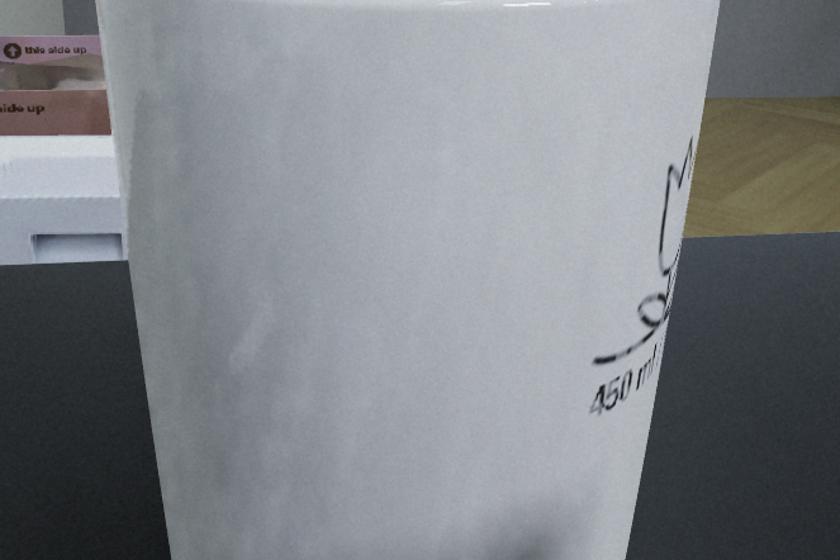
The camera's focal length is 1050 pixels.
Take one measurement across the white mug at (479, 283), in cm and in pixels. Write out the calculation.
Physical span: about 7.0 cm
Edges: (132, 283), (674, 283)
Apparent span = 674 - 132 = 542 px
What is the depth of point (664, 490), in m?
0.24
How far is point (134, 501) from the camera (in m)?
0.23
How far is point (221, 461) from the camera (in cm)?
13.4
